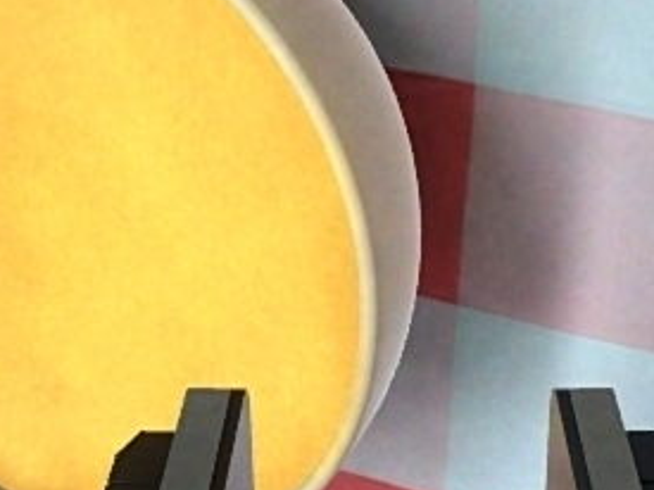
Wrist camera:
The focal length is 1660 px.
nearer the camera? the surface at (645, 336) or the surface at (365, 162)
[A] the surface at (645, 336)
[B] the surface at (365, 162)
B
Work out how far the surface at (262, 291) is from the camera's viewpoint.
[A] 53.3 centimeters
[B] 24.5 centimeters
B
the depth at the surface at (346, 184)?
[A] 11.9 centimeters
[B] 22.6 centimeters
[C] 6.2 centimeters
B
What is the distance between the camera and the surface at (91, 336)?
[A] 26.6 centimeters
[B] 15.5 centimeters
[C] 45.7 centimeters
A
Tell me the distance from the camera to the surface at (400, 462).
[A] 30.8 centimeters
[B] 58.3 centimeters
A
